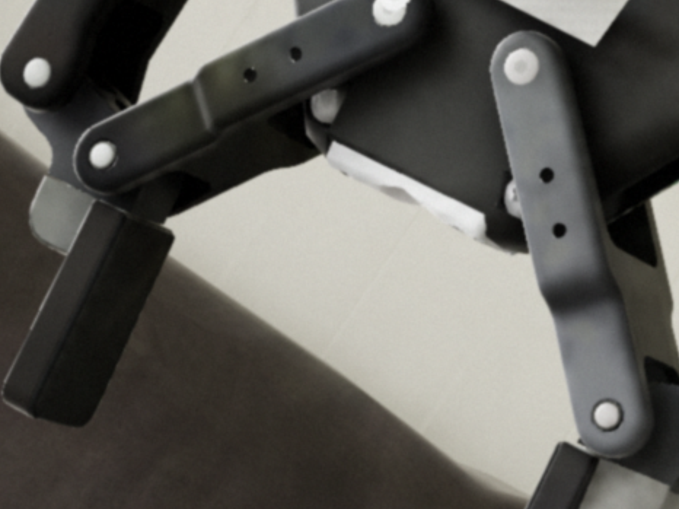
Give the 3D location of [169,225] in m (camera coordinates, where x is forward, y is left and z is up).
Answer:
(2.455, 0.114, 0.020)

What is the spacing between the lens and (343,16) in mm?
585

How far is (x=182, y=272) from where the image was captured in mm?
2327

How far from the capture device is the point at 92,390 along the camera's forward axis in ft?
2.029

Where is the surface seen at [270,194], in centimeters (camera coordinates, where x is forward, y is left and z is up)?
(245.7, 4.7, 4.0)

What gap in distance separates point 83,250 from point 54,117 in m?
0.025

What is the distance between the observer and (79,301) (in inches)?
23.72

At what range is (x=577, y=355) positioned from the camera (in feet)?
1.848

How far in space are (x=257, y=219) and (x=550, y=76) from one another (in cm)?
189.2

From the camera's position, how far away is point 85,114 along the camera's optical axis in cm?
61.1

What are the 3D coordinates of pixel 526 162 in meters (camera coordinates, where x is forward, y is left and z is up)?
(0.567, -0.029, 0.014)

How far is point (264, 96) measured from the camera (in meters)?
0.588

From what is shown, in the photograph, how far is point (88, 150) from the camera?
60.3 cm

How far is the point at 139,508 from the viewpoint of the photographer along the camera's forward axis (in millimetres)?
2201

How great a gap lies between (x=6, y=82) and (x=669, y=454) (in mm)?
132
